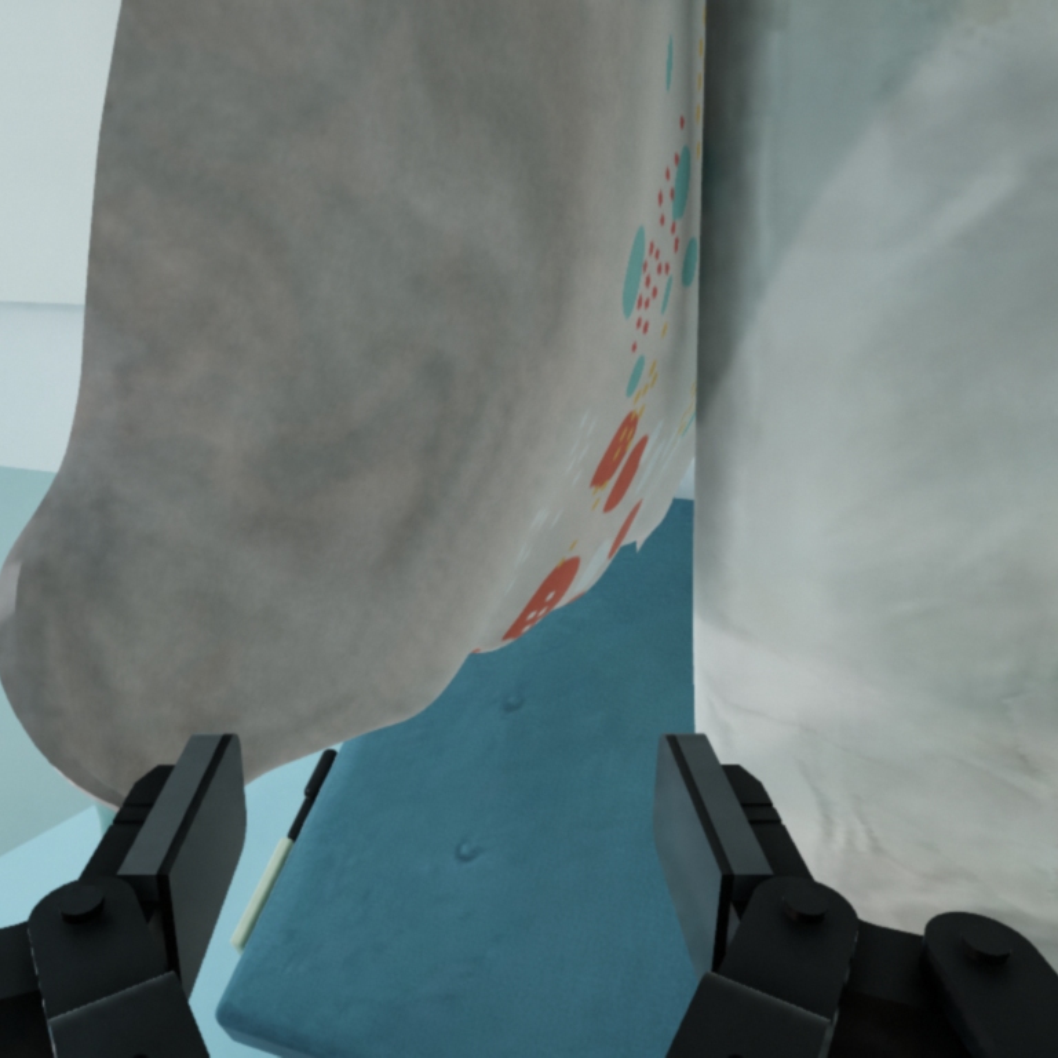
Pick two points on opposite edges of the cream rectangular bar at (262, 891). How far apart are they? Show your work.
Real span ≈ 13.9 cm
Opposite edges: (235, 949), (287, 839)
Apparent span = √((287 − 235)² + (949 − 839)²) = 122 px
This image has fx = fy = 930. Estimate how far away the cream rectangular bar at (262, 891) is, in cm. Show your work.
Distance from the camera = focal length × real span / apparent span = 930 × 13.9 / 122 = 106.0 cm
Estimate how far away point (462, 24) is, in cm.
16.1
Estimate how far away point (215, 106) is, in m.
0.141
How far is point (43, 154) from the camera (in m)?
1.457
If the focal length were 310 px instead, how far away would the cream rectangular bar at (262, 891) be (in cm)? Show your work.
Distance from the camera = focal length × real span / apparent span = 310 × 13.9 / 122 = 35.3 cm
